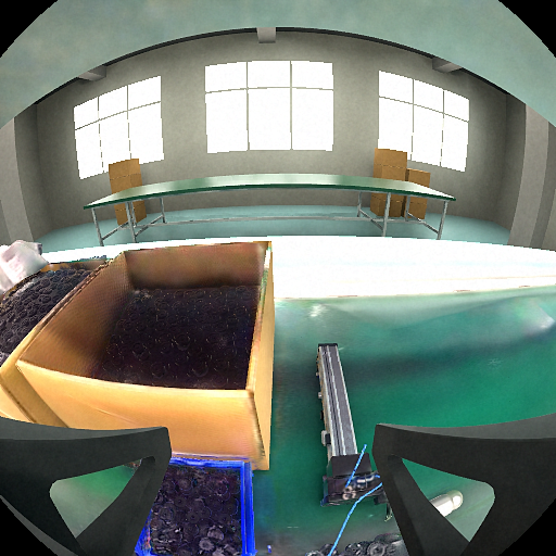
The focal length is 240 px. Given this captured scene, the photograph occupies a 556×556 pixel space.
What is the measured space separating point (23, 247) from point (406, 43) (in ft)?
2.34

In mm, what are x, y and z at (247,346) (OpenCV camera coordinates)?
(-45, 99, 341)

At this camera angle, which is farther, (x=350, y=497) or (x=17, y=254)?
(x=17, y=254)

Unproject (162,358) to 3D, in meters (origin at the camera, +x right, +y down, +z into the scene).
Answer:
(-0.173, 0.121, 0.325)

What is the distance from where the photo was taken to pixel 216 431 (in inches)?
7.36

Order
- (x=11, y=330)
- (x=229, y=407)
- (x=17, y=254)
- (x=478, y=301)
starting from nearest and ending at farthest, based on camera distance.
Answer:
(x=229, y=407)
(x=11, y=330)
(x=17, y=254)
(x=478, y=301)

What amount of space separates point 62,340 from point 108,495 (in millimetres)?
222

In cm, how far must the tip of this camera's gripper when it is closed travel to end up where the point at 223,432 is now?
14.5

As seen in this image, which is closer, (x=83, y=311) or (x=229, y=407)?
(x=229, y=407)

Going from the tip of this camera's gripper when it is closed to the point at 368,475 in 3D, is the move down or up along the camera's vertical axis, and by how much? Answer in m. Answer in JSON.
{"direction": "down", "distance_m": 0.153}

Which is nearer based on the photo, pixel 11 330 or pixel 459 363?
pixel 11 330

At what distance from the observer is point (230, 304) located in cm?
41.7

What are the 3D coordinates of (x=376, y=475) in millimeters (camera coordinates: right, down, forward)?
(108, 217, 192)

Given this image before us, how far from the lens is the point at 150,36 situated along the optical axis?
5.62 inches

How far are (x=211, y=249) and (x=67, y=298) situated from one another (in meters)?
0.27

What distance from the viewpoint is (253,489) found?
0.22 metres

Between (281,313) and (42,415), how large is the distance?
49.5cm

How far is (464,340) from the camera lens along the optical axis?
0.42m

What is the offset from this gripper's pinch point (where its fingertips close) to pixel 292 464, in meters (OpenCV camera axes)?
(0.022, 0.174, 0.173)

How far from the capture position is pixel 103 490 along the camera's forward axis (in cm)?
17.5

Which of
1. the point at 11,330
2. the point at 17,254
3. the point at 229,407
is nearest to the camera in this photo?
the point at 229,407

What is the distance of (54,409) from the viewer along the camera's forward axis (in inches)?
7.34

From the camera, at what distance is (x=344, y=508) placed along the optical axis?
0.616ft

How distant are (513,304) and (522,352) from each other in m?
0.24

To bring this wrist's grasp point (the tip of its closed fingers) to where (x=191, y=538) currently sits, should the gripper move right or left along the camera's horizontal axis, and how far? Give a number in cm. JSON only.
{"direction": "left", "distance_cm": 8.3}

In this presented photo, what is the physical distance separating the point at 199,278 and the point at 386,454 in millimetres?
437

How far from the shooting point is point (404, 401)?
12.51 inches
